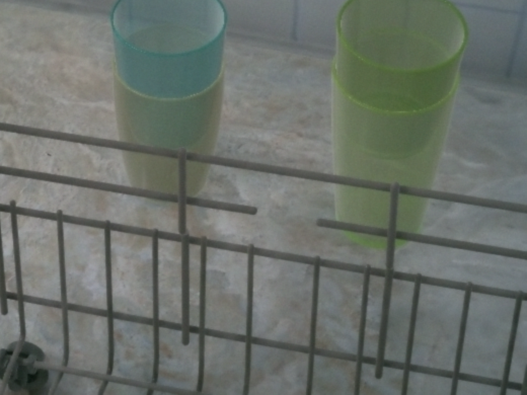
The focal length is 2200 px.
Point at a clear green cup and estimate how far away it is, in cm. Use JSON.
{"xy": [399, 22], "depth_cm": 144.2}
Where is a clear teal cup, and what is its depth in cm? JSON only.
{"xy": [164, 28], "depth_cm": 149.3}
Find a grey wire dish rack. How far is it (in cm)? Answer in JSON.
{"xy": [29, 372], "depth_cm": 138.0}
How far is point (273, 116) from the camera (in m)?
1.59
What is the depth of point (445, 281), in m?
1.26
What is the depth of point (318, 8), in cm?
168.5
